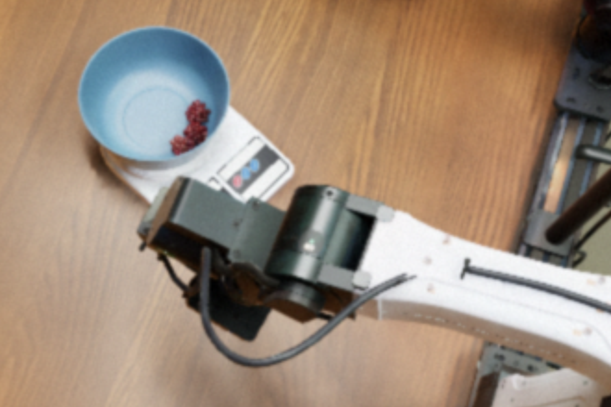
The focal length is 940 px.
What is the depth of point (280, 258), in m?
0.615
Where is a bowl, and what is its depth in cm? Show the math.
Position in the image: (156, 60)
Edges: (103, 147), (207, 44)
Apparent size = √((207 − 103)² + (147 − 44)²) = 146 px
Physical size ≈ 16.4 cm
Depth = focal length × physical size / apparent size = 940 × 16.4 / 146 = 105.6 cm
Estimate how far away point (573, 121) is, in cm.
109.3
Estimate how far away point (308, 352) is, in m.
1.040
